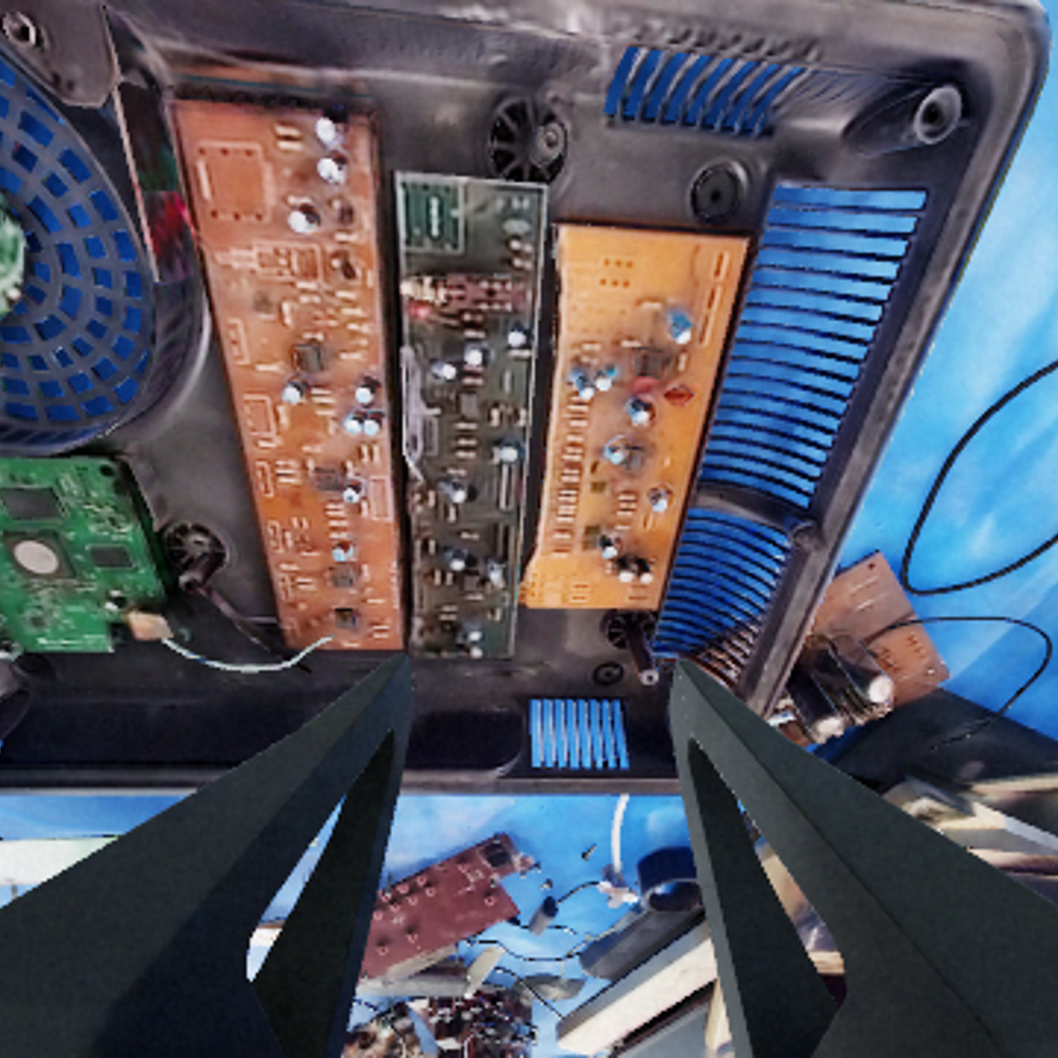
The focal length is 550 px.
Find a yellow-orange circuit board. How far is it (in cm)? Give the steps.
Pixel: (621, 439)
Edge pixels: (624, 608), (650, 229)
Size in pixels = √((650 - 624)² + (608 - 229)²) = 380 px
Physical size ≈ 15.2 cm
Depth = focal length × physical size / size in pixels = 550 × 15.2 / 380 = 22.0 cm
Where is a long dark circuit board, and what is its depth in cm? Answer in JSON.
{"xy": [465, 236], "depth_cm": 17.3}
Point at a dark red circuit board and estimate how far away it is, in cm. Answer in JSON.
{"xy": [474, 886], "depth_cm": 36.6}
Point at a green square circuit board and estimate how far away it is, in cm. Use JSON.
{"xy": [22, 556], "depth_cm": 21.6}
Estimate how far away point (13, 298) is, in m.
0.173
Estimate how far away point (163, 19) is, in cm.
13.5
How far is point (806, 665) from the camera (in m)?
0.288
